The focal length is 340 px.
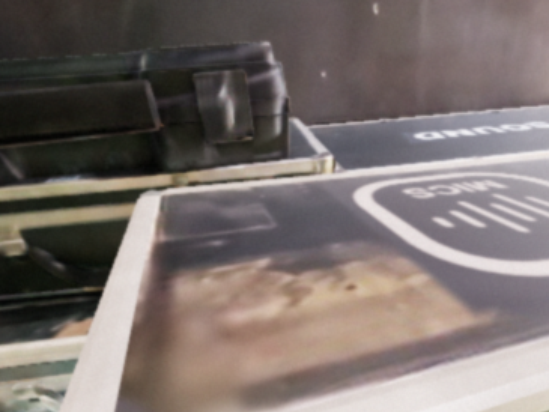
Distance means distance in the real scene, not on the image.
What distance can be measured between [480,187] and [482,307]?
104 millimetres

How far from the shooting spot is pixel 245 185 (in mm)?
170

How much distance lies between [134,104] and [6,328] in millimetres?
259

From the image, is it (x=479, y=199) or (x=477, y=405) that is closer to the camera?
(x=477, y=405)

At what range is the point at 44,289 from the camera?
1.248 feet

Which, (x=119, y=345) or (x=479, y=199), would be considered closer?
(x=119, y=345)

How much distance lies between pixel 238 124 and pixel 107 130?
0.345 feet

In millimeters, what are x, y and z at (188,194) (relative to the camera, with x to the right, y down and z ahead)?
(-36, -2, 161)

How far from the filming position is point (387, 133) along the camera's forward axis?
51.4 centimetres

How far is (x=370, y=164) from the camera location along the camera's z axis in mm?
381

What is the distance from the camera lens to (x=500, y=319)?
6.1 centimetres

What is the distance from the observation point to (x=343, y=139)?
0.500 m

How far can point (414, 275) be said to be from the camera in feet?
0.263

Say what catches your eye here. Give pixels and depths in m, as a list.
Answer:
- silver framed black case [226, 367]: 0.055 m
- black carry case [133, 116]: 0.302 m

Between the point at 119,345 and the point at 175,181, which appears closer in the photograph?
the point at 119,345

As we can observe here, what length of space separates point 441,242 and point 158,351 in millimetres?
82

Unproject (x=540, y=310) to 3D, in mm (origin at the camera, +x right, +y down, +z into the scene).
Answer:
(56, 22, 63)

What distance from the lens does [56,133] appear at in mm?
299
